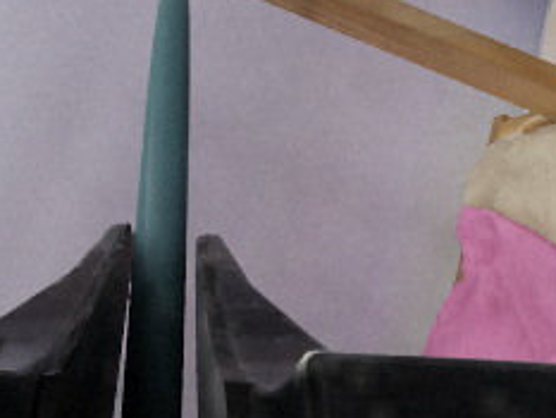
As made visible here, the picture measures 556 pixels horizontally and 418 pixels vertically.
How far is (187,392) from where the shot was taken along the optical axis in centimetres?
59.8

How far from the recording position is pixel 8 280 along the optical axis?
559 millimetres

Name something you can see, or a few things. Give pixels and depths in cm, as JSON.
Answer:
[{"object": "teal plastic clothes hanger", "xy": [165, 263], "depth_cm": 13.6}]

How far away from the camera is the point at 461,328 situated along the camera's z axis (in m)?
0.513

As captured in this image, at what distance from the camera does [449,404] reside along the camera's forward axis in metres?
0.037

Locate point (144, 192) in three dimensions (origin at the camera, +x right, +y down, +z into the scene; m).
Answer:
(-0.032, -0.004, 0.143)

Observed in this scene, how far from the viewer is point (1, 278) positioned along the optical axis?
0.557 m

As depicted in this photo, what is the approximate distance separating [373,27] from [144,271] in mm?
380

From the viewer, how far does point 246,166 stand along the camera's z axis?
64.6 centimetres

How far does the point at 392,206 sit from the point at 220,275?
0.588 m

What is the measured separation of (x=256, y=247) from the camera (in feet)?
2.092

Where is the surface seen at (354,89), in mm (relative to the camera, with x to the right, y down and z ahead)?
(78, -135, 697)

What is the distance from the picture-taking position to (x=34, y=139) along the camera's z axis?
582 millimetres
